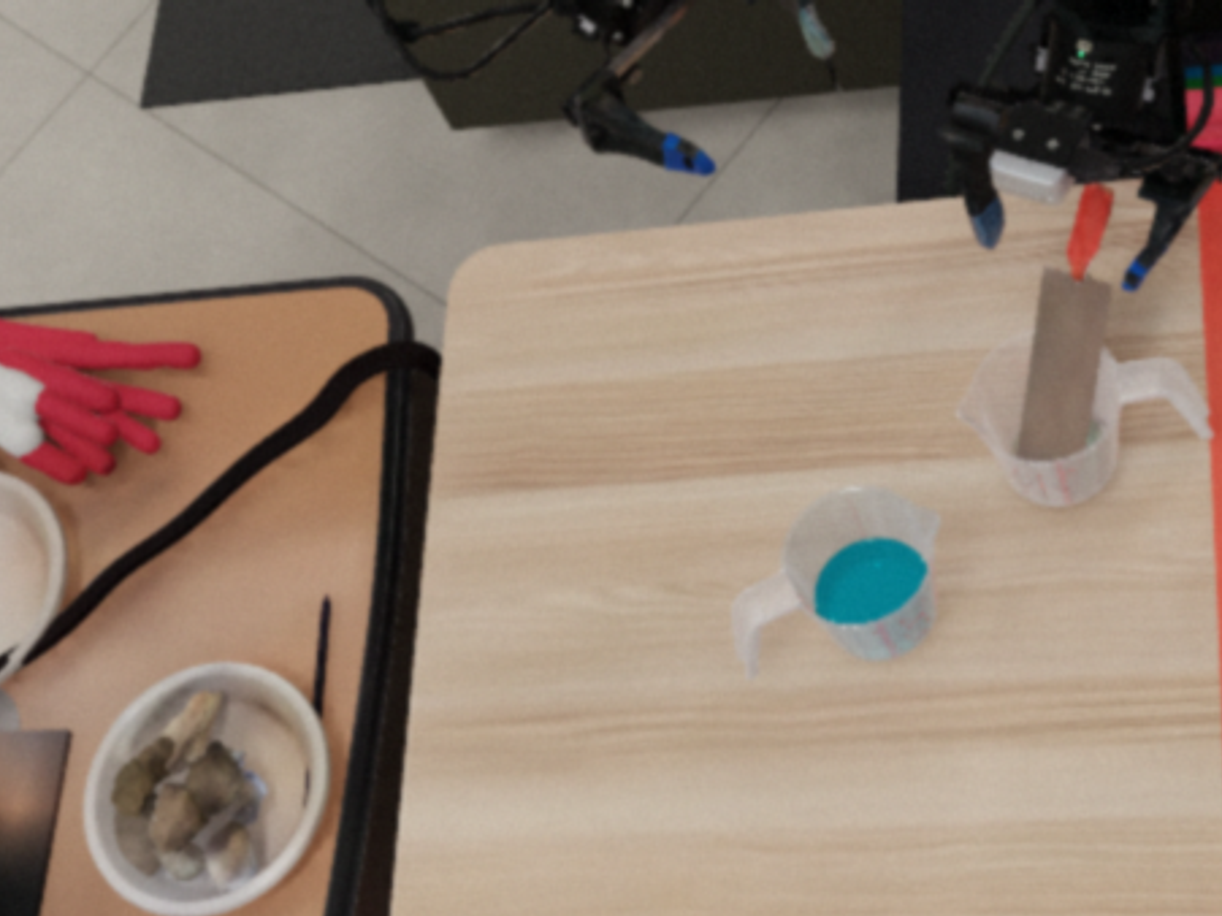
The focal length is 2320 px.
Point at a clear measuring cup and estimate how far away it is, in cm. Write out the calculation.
Pixel: (846, 543)
Edges: (742, 590), (934, 564)
Span in pixels = √((934 − 742)² + (590 − 564)²) = 194 px
True span ≈ 11.8 cm
Distance from the camera = focal length × true span ÷ span in pixels = 2320 × 11.8 ÷ 194 = 141.1 cm
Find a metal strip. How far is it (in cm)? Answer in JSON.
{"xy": [1058, 307], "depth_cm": 141.4}
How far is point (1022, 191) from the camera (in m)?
1.252
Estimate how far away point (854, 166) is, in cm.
252.2
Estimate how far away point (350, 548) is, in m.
1.598
